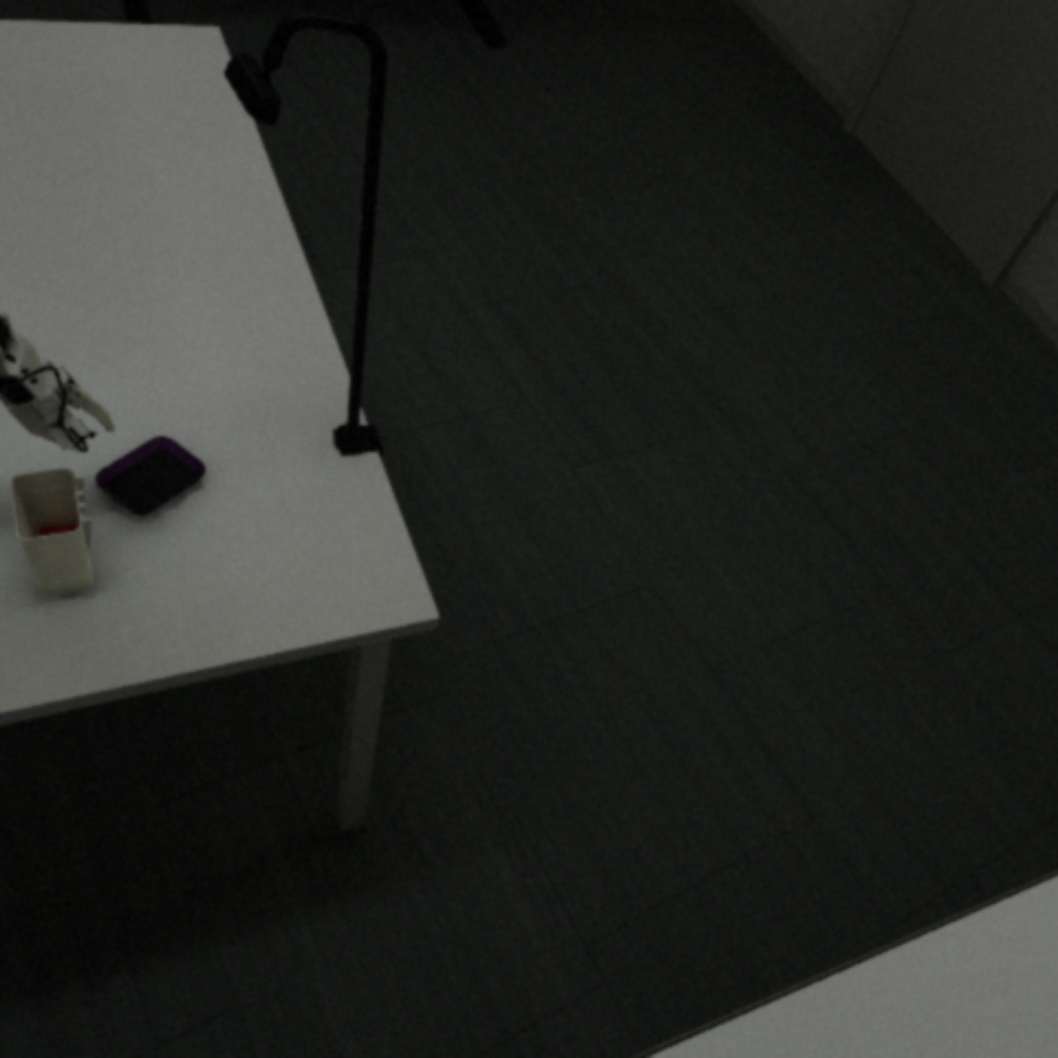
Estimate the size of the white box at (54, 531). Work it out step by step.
Actual size ~ 13.3 cm
Endpoints: (46, 471), (63, 592)
Size in the image = sqrt((63 - 46)**2 + (592 - 471)**2) = 122 px
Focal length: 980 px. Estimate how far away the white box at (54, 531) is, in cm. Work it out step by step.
Depth = focal length * actual size / size in the image = 980 * 13.3 / 122 = 106.8 cm
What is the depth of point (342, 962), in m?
1.589
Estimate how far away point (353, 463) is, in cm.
129.9
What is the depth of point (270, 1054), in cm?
148.8
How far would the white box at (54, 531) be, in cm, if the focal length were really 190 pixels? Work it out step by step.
Depth = focal length * actual size / size in the image = 190 * 13.3 / 122 = 20.7 cm
